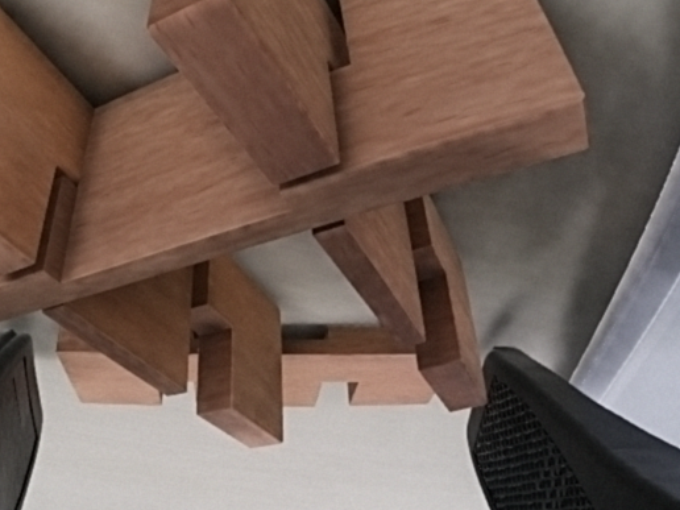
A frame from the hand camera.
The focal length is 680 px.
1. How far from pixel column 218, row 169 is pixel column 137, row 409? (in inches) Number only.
4.3
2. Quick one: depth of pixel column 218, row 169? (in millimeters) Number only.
61
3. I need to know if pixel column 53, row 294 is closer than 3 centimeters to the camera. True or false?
False
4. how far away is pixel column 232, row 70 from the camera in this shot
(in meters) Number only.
0.043
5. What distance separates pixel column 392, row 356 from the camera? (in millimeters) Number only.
123
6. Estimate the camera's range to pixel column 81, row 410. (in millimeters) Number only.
153
